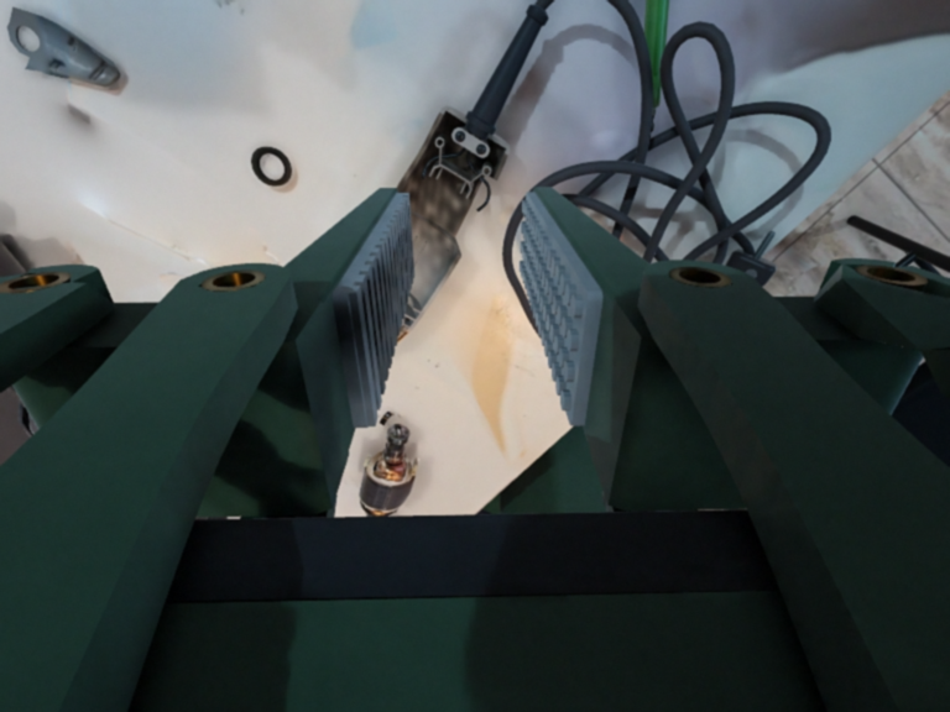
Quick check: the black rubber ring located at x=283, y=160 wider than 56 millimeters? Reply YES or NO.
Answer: NO
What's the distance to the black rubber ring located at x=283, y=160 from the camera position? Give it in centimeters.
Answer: I'd say 27.0 centimeters.
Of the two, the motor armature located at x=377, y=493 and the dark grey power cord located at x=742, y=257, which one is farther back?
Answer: The motor armature is deeper.
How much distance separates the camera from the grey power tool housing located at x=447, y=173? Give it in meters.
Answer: The grey power tool housing located at x=447, y=173 sits about 0.268 meters away.
